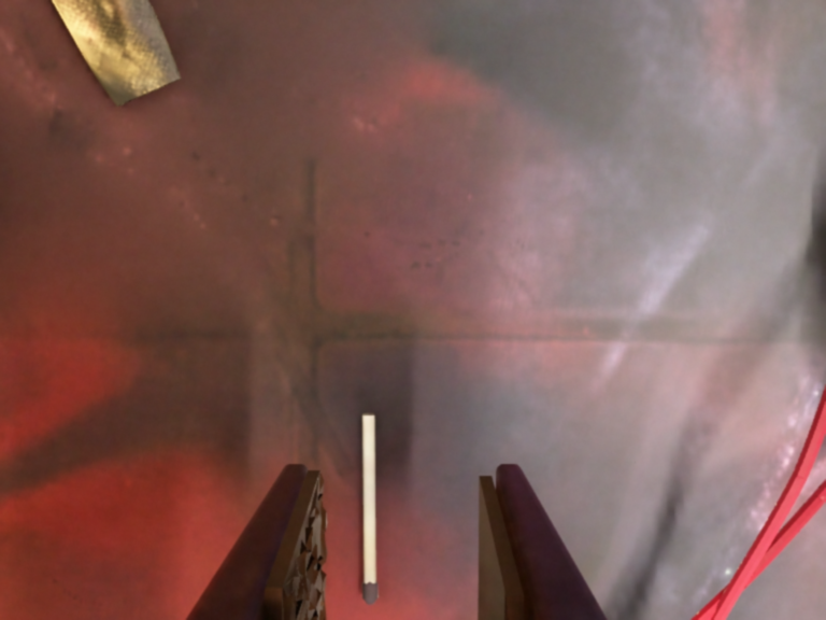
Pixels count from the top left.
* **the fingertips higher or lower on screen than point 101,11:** lower
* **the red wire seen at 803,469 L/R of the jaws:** right
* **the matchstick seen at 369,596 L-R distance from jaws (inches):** left 0.3
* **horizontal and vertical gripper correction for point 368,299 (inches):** left 0.3; up 1.4
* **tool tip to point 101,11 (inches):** 4.4
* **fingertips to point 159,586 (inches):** 2.8
